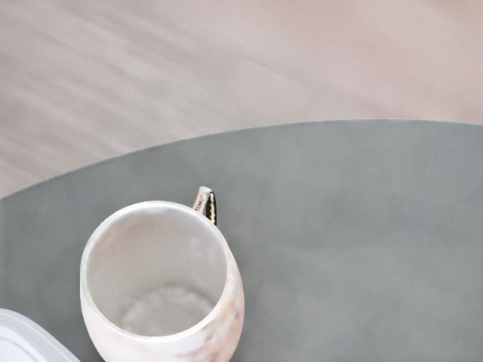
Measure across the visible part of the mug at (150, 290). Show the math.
Physical span ≈ 8.8 cm
Edges: (81, 308), (237, 268)
Apparent span = √((237 − 81)² + (308 − 268)²) = 161 px
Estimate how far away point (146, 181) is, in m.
0.83
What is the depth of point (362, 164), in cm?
83.3
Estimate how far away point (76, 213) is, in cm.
82.4
